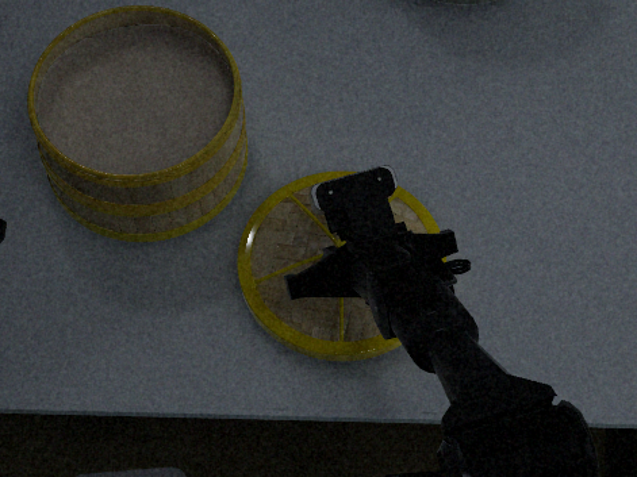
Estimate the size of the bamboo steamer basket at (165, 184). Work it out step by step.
Real size ~ 20.9 cm
Opposite edges: (35, 134), (241, 83)
Apparent size = sqrt((241 - 35)**2 + (134 - 83)**2) = 212 px
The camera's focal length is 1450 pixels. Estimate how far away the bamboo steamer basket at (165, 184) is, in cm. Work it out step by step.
Distance = focal length * real size / apparent size = 1450 * 20.9 / 212 = 142.9 cm
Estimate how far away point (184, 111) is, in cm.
148.1
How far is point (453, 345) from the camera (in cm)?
106.9
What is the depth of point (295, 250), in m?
1.468
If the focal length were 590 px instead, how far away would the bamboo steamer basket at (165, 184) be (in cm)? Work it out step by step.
Distance = focal length * real size / apparent size = 590 * 20.9 / 212 = 58.2 cm
